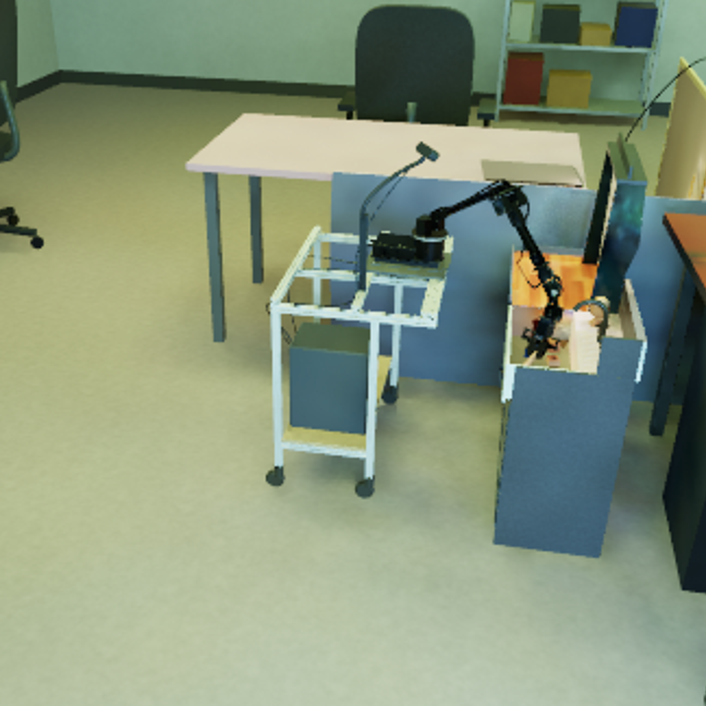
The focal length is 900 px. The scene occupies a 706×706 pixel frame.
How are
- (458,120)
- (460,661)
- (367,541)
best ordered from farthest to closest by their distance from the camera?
(458,120), (367,541), (460,661)

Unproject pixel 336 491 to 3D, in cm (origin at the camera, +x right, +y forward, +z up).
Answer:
(-4.8, 258.1, -39.9)

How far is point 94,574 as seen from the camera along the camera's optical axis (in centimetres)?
225.2

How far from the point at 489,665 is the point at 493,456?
0.833 meters

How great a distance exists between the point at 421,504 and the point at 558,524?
39.7cm

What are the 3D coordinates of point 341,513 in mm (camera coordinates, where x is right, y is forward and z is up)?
(-34, 2494, -446)

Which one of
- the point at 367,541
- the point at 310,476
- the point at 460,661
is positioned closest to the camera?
the point at 460,661

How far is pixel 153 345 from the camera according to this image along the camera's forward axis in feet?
10.948

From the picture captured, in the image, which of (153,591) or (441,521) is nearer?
(153,591)

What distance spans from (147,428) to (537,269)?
4.378ft

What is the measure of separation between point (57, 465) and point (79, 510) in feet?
0.804

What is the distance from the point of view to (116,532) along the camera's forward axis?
2395mm

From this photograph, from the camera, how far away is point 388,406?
2.997m

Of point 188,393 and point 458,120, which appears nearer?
point 188,393

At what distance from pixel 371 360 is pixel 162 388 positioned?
1.011 meters

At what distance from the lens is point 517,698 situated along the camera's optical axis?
6.397 feet

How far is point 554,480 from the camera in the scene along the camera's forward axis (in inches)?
89.27

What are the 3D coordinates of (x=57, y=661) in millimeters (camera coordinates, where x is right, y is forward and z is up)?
(-664, 2001, -694)

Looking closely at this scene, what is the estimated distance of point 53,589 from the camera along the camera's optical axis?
2201 millimetres

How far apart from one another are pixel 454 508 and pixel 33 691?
46.50 inches

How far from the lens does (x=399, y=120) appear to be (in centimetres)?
364.9

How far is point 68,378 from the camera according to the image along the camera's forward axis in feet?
10.205
